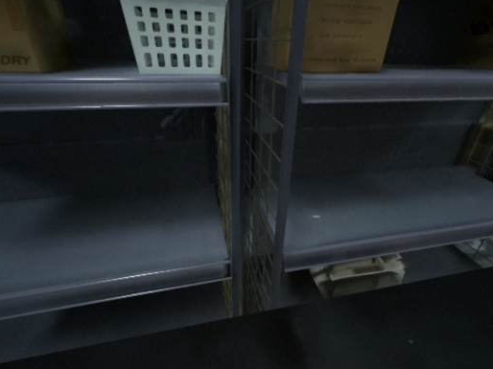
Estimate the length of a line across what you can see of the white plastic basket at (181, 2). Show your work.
Actual span ≈ 11.2 cm
Edge pixels: (128, 30), (223, 39)
Span in the image = √((223 − 128)² + (39 − 30)²) = 95 px
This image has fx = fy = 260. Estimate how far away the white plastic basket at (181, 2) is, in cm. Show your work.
Distance = focal length × actual span ÷ span in the image = 260 × 11.2 ÷ 95 = 30.7 cm
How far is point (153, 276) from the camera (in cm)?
43.5
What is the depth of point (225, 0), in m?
0.31
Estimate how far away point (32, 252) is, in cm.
46.8
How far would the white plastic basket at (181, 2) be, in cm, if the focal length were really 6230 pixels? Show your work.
Distance = focal length × actual span ÷ span in the image = 6230 × 11.2 ÷ 95 = 734.5 cm
